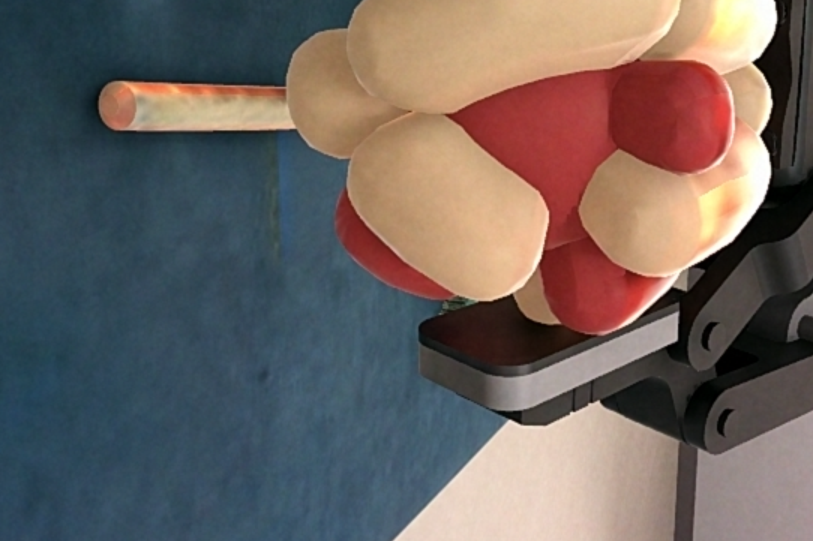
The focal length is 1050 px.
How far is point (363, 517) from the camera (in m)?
0.491
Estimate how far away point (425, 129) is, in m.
0.130
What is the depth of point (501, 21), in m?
0.119
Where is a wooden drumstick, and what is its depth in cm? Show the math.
Pixel: (216, 104)
Edges: (197, 84), (197, 130)
Apparent size = 130 − 84 = 46 px
Actual size ≈ 1.5 cm
Depth = focal length × actual size / apparent size = 1050 × 1.5 / 46 = 34.2 cm
